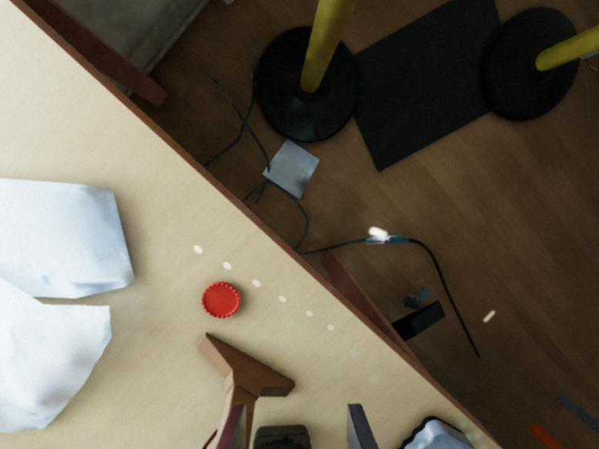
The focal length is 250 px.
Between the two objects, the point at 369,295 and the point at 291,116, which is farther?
the point at 369,295

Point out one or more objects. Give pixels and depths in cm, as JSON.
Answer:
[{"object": "mat", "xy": [396, 77], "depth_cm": 90.6}, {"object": "red disc", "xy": [216, 296], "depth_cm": 21.1}, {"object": "barrier post", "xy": [298, 82], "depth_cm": 82.4}]

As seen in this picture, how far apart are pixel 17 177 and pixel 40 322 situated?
0.361 feet

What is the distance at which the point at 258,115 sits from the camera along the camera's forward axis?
0.891 metres

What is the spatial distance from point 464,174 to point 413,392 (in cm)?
97.3

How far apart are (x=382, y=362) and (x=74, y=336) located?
0.266 m

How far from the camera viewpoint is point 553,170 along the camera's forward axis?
102.0cm

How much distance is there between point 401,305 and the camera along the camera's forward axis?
106.7 cm

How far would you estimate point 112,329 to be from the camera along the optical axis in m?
0.213

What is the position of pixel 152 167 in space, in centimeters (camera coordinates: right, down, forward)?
(-11.4, -4.3, 19.4)

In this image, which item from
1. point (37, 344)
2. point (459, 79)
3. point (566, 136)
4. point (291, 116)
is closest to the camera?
point (37, 344)

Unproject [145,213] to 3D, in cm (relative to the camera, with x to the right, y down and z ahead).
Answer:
(-12.4, -0.8, 20.0)

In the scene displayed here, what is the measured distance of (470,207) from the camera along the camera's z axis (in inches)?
40.02

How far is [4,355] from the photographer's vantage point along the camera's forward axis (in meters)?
0.185

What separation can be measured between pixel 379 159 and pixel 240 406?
3.127 ft

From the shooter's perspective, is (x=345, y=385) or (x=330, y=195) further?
(x=330, y=195)

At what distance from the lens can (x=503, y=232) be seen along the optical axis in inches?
41.24

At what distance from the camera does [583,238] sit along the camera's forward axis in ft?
3.559
